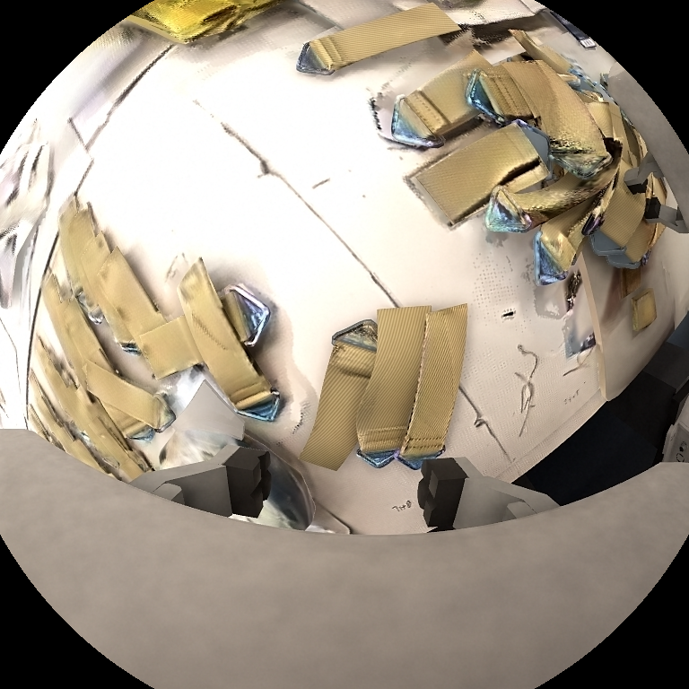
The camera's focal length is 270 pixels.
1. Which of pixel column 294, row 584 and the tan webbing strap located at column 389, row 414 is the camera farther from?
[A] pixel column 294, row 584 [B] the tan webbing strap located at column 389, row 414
[B]
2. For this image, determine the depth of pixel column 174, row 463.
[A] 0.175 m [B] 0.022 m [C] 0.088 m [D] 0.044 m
[A]
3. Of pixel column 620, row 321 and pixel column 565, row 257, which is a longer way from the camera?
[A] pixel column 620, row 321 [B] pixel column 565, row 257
[A]
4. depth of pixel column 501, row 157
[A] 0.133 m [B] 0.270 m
[A]
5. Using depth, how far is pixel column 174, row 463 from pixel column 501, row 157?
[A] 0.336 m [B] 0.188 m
[A]
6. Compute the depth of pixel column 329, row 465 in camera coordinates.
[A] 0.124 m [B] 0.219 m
[B]
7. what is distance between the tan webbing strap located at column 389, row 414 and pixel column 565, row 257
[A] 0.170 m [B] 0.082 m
[A]
